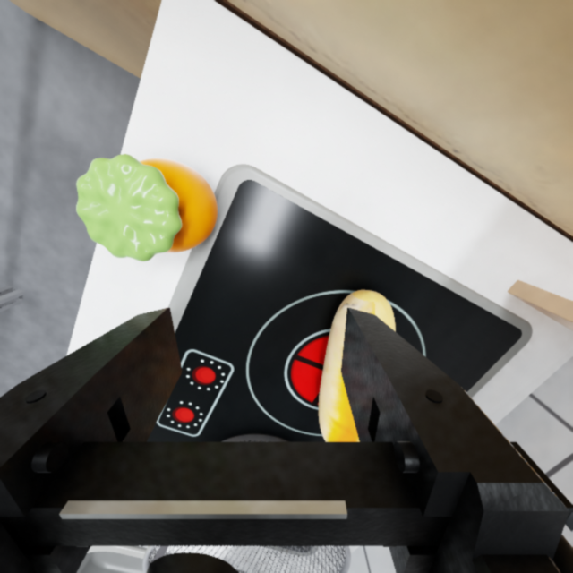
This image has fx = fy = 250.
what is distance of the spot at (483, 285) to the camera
approximately 6 inches
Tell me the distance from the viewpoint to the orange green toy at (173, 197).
approximately 3 inches
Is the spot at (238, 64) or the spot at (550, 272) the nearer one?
the spot at (238, 64)
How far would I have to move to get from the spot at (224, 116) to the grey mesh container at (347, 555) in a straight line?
approximately 10 inches
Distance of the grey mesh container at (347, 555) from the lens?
approximately 6 inches
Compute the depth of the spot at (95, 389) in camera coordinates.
approximately 2 inches
